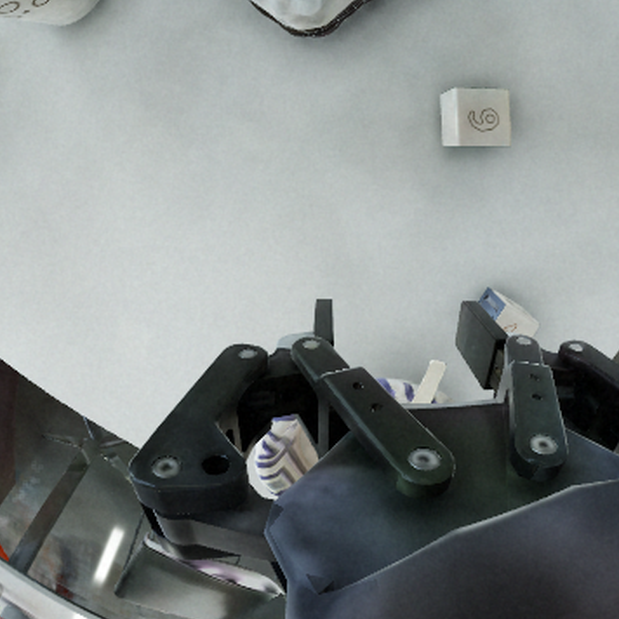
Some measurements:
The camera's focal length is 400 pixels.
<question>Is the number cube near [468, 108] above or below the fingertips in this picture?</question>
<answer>In the picture, the number cube near [468, 108] is above the fingertips.</answer>
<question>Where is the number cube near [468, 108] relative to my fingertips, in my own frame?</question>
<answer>Travel 4.1 cm right, 9.3 cm up and 3.7 cm forward.</answer>
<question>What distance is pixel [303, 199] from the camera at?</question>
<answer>Maybe 22.0 cm.</answer>
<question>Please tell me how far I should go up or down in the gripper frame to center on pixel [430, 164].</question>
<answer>Just 6.3 cm up.</answer>
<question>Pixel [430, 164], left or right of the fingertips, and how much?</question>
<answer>Should be 3.0 cm right.</answer>
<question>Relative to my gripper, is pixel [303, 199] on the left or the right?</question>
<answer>Left, no doubt.</answer>
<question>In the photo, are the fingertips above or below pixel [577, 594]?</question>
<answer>The fingertips appear above pixel [577, 594] in the photo.</answer>
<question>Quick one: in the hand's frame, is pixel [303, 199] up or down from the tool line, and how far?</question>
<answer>Offset is 4.3 cm up.</answer>
